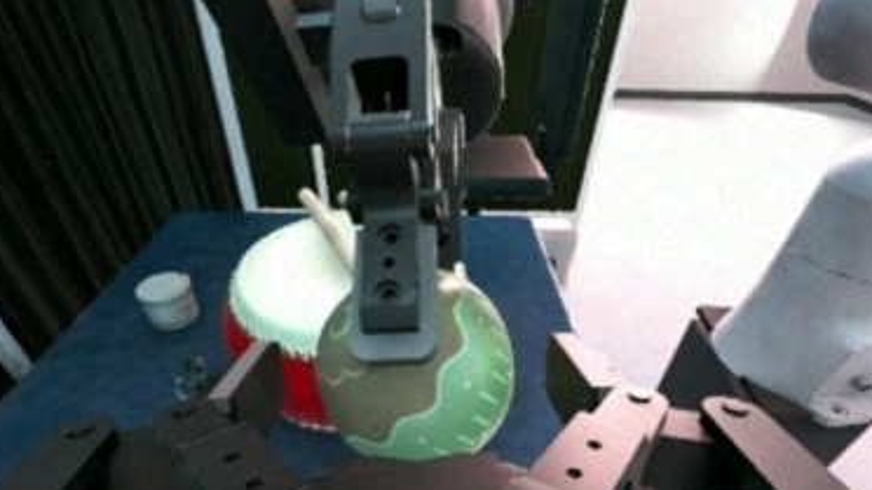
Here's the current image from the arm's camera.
**Question:** Which of the surface at <474, 3> and the wooden drumstick at <329, 226> has the smaller distance to the fingertips?
**Answer:** surface at <474, 3>

